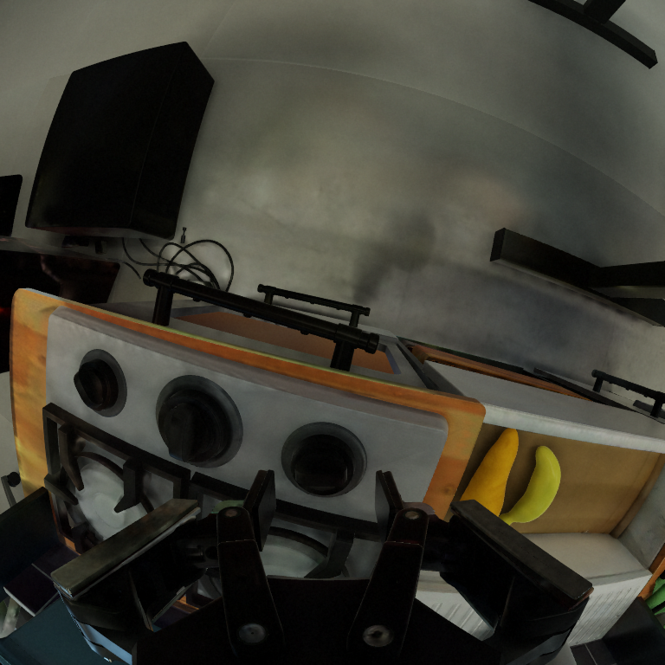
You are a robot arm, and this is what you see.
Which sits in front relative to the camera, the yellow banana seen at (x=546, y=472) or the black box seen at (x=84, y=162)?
The yellow banana.
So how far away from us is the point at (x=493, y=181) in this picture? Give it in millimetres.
Its depth is about 702 millimetres.
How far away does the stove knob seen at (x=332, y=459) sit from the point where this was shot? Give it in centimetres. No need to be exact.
Looks like 17 centimetres.
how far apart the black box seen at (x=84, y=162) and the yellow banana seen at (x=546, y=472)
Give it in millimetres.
Close to 1000 millimetres.
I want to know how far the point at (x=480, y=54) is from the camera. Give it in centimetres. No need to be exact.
66 centimetres or so.
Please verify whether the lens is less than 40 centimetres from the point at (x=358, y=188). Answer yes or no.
No
